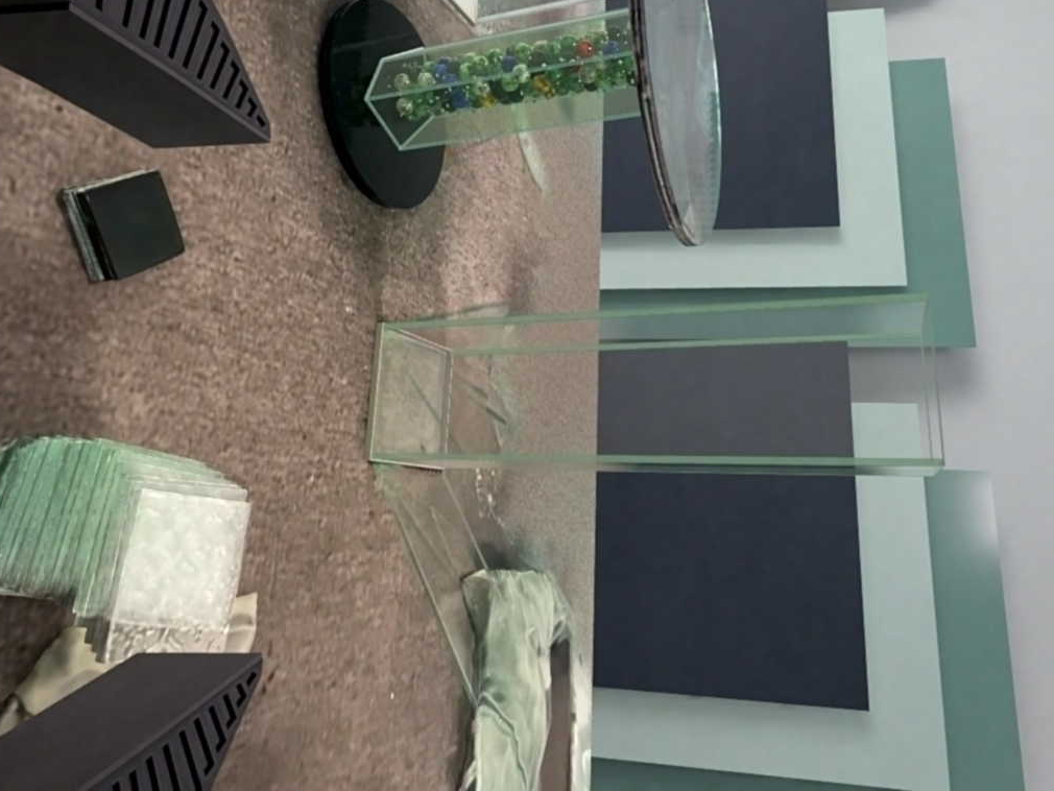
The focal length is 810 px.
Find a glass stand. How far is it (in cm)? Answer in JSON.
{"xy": [588, 65], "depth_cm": 59.6}
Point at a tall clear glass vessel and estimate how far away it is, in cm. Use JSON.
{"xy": [509, 379], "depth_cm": 62.0}
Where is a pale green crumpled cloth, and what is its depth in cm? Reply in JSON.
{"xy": [525, 639], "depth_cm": 81.5}
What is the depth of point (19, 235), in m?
0.40
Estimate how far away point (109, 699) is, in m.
0.14
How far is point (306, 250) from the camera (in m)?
0.60
